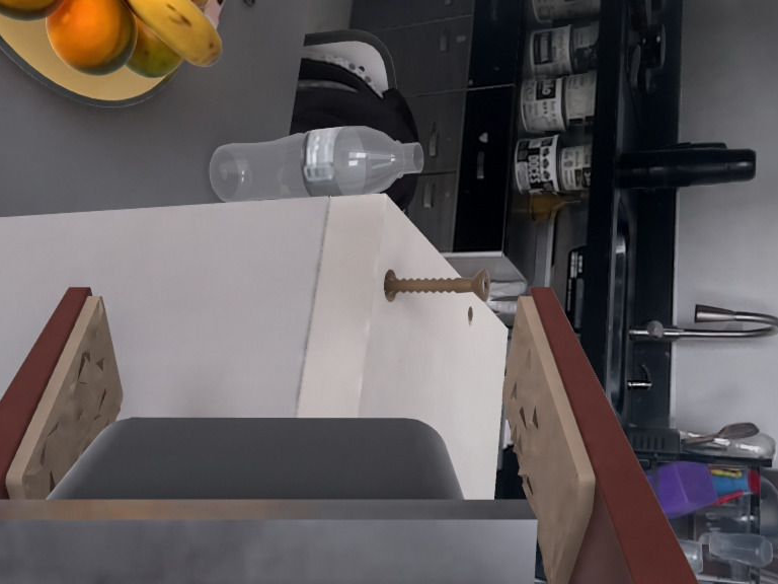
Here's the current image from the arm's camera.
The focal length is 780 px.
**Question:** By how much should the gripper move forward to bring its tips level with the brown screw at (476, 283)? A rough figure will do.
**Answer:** Around 4 centimeters.

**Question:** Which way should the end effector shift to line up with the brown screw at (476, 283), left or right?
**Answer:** Right.

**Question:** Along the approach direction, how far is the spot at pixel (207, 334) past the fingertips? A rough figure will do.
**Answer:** Around 5 centimeters.

